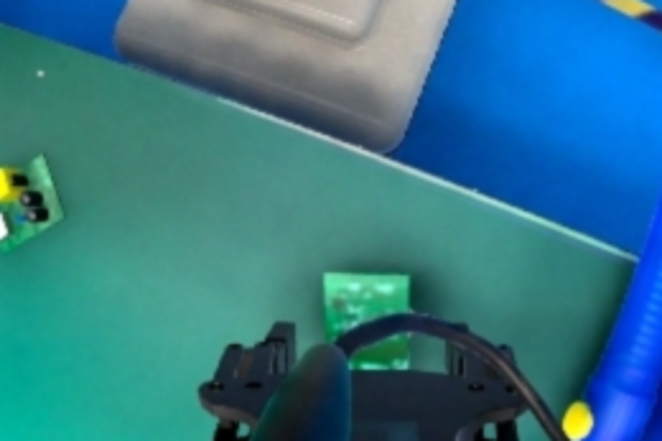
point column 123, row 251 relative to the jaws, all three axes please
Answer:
121 mm to the left, 29 mm up and 38 mm forward.
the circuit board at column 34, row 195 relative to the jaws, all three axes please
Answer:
168 mm to the left, 57 mm up and 29 mm forward.
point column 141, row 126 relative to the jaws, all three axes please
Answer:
112 mm to the left, 89 mm up and 43 mm forward.
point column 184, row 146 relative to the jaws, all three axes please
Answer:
88 mm to the left, 79 mm up and 42 mm forward.
